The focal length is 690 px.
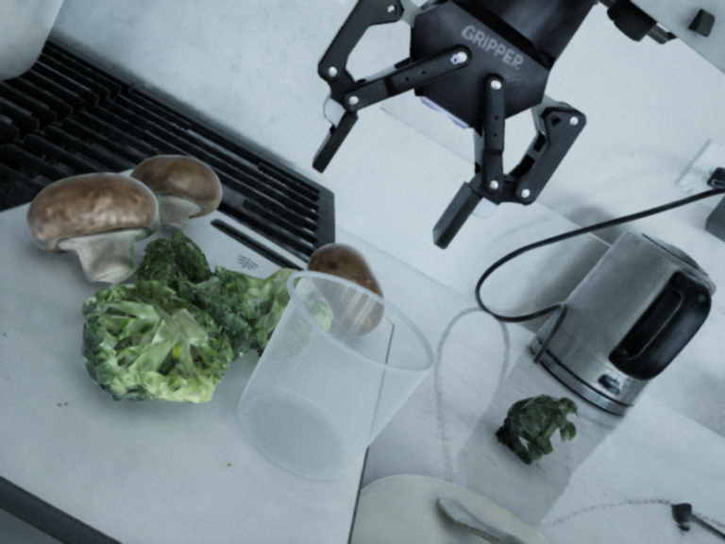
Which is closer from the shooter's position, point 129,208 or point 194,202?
point 129,208

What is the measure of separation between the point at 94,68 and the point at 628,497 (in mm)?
658

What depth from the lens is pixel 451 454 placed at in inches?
19.70

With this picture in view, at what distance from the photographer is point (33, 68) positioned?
609 millimetres

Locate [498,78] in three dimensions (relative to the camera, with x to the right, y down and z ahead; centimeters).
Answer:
(7.2, -10.2, 36.5)

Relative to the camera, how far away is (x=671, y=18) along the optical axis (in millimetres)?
283

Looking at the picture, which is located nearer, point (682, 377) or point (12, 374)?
point (12, 374)

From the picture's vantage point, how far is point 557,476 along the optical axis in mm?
568

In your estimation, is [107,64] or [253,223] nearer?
[253,223]

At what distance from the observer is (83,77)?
0.648 m

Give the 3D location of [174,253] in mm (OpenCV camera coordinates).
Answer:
(-96, -9, 350)

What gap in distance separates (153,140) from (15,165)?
18.2cm

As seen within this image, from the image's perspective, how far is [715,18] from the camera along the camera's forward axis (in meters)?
0.279

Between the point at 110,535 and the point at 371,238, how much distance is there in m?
0.679

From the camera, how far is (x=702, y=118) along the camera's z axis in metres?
0.860

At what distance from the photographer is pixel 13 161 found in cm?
43.1

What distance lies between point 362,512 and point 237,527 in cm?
13.7
